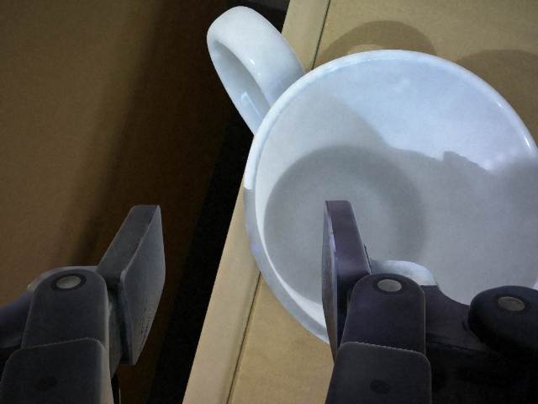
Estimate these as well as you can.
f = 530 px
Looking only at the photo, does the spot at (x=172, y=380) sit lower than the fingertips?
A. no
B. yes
B
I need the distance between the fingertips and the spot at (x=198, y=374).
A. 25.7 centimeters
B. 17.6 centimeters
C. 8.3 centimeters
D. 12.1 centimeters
D
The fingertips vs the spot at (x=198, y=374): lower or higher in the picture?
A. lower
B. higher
B
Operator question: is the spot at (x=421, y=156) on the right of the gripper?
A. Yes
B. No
A
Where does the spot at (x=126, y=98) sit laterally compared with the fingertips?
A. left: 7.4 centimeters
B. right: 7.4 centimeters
A
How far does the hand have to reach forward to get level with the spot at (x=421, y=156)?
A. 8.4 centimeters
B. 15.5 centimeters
A
